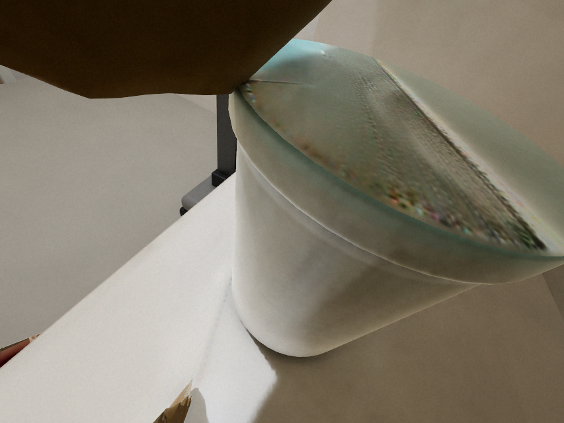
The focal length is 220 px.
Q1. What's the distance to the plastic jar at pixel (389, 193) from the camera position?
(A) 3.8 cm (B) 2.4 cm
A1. (A) 3.8 cm

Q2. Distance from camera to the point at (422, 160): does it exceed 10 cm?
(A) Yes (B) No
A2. (B) No

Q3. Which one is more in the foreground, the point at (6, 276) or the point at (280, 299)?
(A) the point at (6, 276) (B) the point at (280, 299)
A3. (B) the point at (280, 299)

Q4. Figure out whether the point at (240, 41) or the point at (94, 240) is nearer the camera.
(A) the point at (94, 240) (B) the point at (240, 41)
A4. (B) the point at (240, 41)

